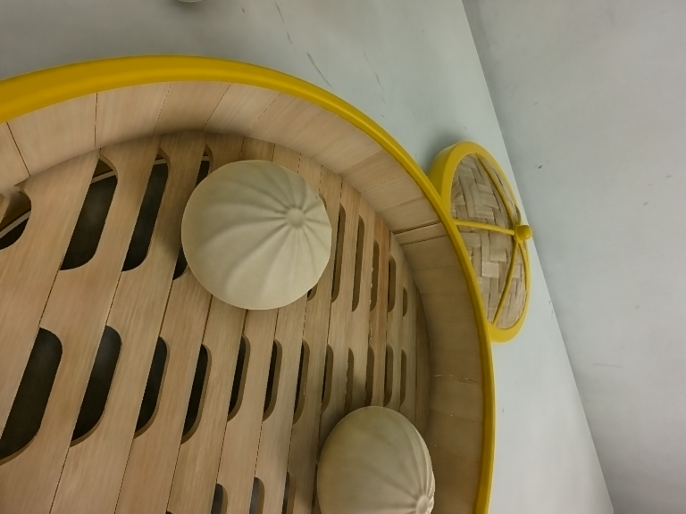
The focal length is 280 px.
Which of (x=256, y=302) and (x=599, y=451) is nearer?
(x=256, y=302)

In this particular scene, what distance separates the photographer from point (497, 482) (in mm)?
273

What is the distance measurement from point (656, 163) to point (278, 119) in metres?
0.469

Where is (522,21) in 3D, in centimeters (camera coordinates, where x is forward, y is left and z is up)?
(37.6, -23.8, 31.1)

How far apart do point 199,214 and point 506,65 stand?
496 mm

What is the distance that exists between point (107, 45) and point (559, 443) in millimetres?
601

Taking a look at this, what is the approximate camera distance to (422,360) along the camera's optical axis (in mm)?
178

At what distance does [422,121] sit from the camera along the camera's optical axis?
0.281 metres

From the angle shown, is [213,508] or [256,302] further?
[213,508]

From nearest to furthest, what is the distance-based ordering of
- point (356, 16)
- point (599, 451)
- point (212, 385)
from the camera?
point (212, 385)
point (356, 16)
point (599, 451)

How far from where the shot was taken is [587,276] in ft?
1.416

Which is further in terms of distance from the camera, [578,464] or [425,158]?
[578,464]

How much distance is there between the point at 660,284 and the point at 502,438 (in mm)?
314

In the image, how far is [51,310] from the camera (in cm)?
7.7

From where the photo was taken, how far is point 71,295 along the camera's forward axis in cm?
8.0

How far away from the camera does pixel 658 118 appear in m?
0.330

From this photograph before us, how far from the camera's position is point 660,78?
1.045 feet

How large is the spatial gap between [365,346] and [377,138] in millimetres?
102

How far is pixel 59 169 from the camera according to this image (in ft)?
0.270

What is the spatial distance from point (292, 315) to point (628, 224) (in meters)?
0.482

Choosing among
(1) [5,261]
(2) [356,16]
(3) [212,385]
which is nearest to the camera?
(1) [5,261]

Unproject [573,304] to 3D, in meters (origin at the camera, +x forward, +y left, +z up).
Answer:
(0.458, -0.370, -0.077)

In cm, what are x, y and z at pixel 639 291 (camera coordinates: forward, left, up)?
(39.7, -41.4, -4.8)
